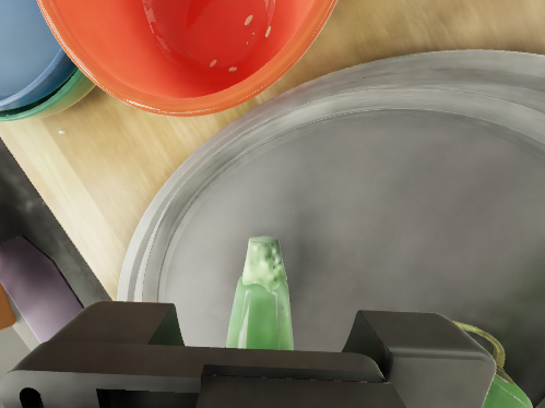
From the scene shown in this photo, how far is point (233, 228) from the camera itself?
13.5 centimetres

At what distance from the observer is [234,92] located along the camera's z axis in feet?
0.23

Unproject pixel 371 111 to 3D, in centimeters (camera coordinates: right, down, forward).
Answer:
(5.1, -4.9, 11.7)

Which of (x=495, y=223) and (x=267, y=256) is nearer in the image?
(x=267, y=256)

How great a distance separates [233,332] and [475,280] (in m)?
0.14

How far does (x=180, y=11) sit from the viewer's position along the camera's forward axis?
10.7 centimetres

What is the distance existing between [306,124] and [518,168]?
0.358ft

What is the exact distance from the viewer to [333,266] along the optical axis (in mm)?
137

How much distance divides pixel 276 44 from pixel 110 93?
0.08 meters

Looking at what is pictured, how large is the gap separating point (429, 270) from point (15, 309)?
6.706ft

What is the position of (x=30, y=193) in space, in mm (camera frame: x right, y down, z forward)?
(-1275, -54, 946)

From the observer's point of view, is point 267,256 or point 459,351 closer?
point 459,351

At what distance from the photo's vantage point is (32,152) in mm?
131

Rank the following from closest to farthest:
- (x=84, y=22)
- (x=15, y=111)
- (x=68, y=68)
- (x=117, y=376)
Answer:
(x=117, y=376), (x=84, y=22), (x=68, y=68), (x=15, y=111)

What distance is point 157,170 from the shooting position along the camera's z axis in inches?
5.15

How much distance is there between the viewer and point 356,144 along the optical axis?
4.76 inches

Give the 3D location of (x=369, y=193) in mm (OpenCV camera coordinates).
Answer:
(53, -6, 127)

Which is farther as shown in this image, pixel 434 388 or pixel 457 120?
pixel 457 120

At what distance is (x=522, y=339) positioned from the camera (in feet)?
0.47

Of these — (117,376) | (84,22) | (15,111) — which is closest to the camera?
(117,376)

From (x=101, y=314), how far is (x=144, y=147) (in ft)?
0.39

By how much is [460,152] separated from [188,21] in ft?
0.53

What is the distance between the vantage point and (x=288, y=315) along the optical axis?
4.40 inches
